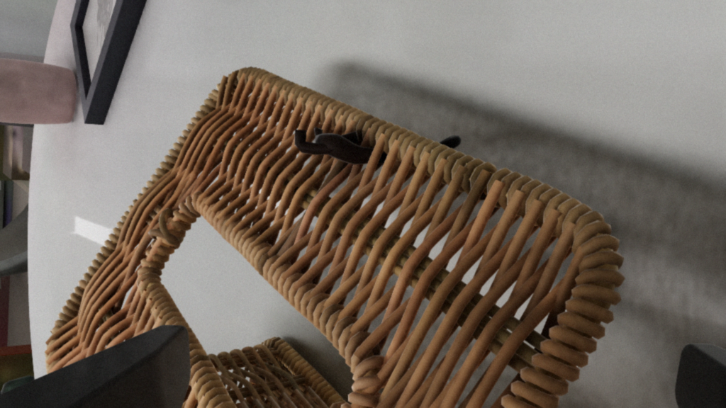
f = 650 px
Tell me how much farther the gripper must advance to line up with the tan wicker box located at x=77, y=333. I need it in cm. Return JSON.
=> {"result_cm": 10.8}
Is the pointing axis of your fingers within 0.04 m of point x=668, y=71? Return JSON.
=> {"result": false}
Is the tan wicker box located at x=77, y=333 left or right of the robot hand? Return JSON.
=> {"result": "left"}
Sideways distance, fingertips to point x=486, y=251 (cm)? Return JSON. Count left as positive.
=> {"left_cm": -1.3}
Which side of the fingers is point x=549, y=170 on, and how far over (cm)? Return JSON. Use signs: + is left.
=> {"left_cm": -3.6}
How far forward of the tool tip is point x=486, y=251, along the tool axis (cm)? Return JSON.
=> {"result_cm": 2.8}
